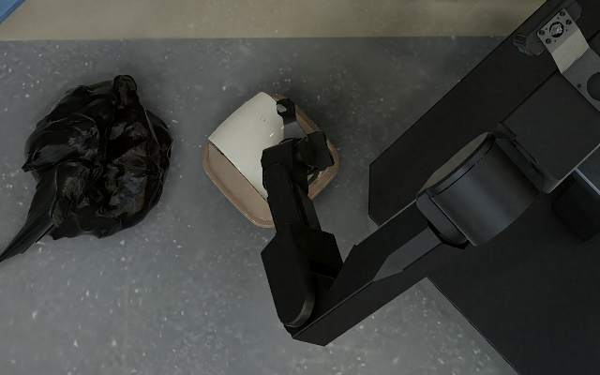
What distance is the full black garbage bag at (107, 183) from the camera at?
I'd say 7.6 ft.
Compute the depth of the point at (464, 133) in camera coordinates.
Maybe 7.1 ft.
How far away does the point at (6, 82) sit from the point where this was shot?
About 8.2 ft from the camera.
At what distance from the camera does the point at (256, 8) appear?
Around 8.2 ft.
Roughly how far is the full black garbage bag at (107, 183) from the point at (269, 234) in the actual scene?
I'd say 1.1 ft.
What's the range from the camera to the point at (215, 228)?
Depth: 8.0 ft.
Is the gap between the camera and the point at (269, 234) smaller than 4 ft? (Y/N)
N
